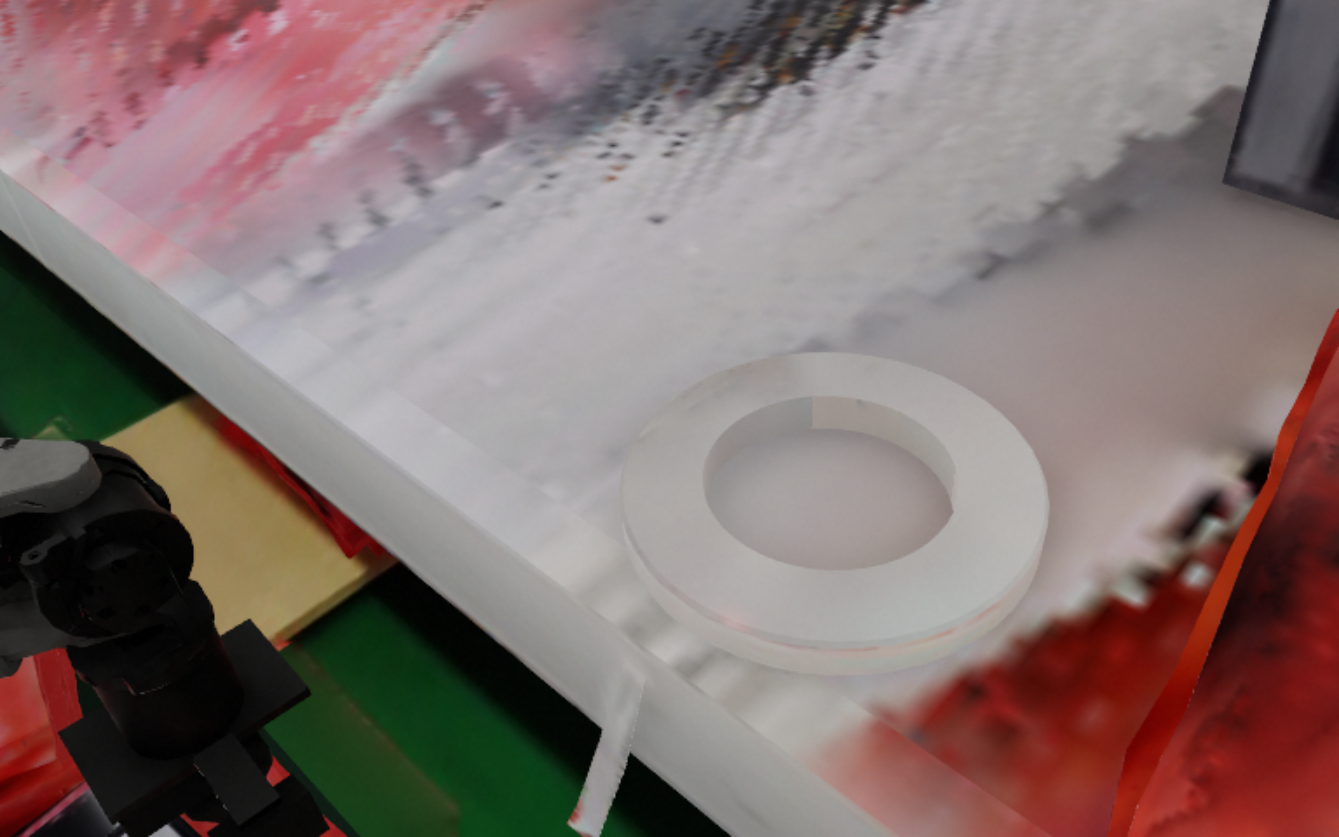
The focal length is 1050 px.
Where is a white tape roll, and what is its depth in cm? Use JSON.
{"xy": [853, 394], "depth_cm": 27.2}
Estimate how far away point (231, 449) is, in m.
1.012
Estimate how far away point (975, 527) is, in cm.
23.4
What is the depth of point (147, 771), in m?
0.500
